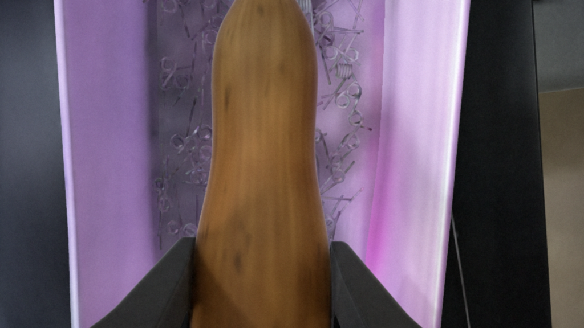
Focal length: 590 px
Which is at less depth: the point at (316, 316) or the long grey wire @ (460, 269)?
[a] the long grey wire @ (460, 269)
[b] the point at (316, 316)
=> b
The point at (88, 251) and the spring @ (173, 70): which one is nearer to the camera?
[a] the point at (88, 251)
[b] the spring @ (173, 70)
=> a
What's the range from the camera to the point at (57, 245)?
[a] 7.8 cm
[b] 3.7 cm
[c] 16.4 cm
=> c
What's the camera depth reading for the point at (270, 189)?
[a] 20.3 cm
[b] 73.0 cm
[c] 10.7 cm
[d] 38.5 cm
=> c
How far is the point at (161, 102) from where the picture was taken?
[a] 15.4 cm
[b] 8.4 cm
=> a
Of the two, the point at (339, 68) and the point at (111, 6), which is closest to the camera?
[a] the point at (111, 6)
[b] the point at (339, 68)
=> a
